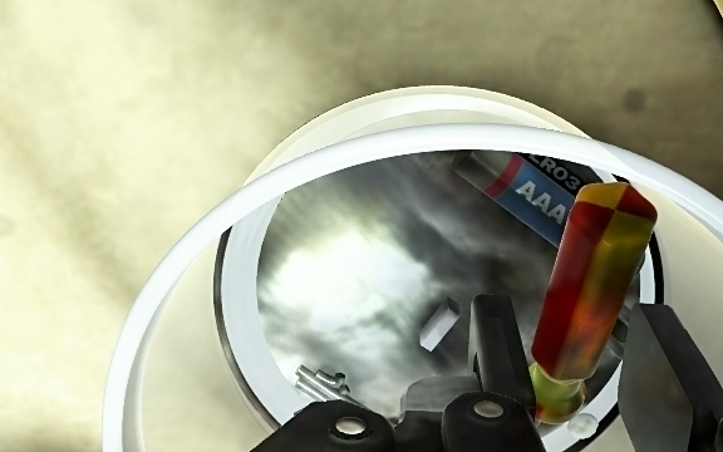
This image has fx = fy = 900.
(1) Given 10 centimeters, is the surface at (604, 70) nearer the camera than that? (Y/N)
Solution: N
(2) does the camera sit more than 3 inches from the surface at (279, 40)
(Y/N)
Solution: Y
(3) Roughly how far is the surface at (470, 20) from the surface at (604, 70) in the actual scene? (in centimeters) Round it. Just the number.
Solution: 3
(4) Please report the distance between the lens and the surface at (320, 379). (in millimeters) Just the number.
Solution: 207
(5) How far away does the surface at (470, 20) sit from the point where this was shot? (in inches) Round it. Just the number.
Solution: 7
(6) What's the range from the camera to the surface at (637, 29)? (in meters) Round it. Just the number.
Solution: 0.18
